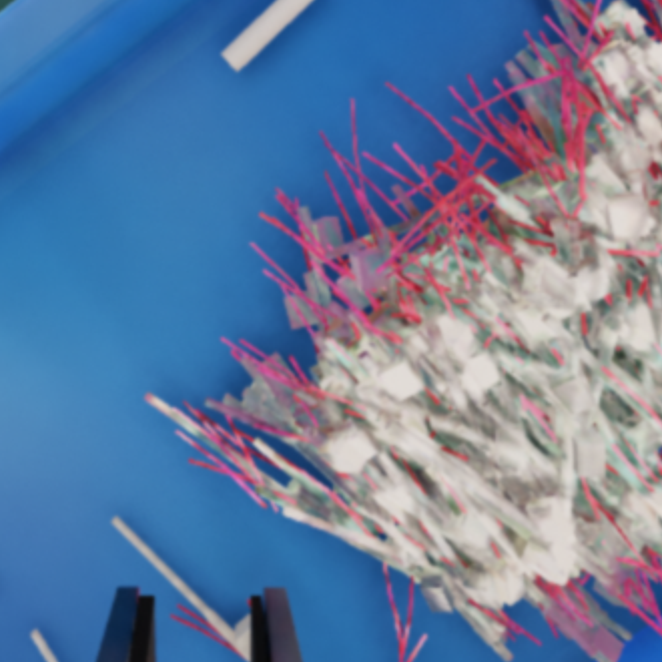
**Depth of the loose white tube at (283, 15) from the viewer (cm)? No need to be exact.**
17 centimeters.

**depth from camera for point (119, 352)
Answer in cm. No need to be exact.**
20 centimeters.

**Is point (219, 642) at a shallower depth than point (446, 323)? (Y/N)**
N.

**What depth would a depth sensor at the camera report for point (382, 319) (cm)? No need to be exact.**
17 centimeters.

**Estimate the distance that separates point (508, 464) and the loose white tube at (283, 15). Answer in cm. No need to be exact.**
12 centimeters.

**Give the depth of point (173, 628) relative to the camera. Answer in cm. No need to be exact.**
23 centimeters.

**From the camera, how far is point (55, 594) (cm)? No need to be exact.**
22 centimeters.

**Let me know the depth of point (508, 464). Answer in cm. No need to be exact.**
18 centimeters.

